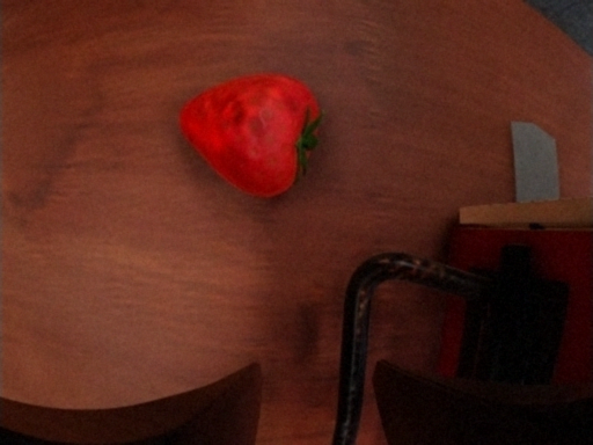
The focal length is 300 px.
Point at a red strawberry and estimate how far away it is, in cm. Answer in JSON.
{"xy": [246, 138], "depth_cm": 7.2}
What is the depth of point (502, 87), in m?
0.136
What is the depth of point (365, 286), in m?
0.081
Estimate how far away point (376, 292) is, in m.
0.121
